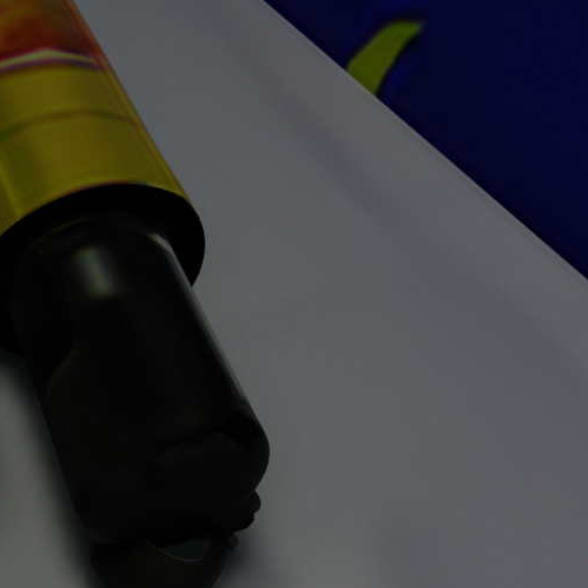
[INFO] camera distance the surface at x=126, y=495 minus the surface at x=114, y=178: -30 mm
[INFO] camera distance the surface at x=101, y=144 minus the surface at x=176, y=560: 31 mm
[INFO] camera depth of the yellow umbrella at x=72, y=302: 160 mm
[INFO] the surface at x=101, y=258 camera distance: 166 mm
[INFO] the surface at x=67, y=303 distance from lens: 161 mm
